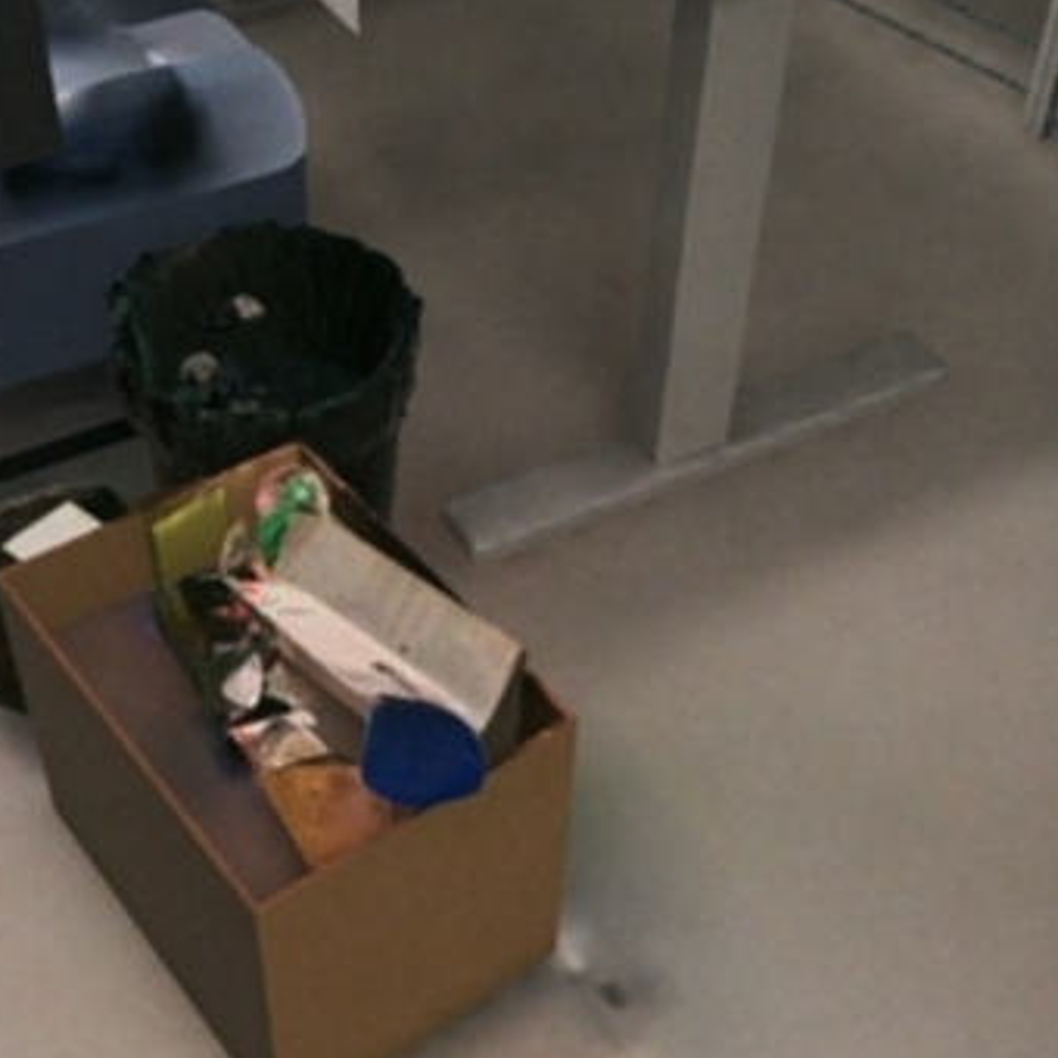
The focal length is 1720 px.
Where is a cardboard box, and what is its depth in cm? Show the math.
Pixel: (343, 583)
Edges: (274, 571), (519, 731)
Apparent size = sqrt((519 - 274)**2 + (731 - 571)**2) = 293 px
True size ~ 19.3 cm
Depth = focal length * true size / apparent size = 1720 * 19.3 / 293 = 113.3 cm
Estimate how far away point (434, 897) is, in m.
1.09
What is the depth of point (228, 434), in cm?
126.3
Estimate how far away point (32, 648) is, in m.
1.16
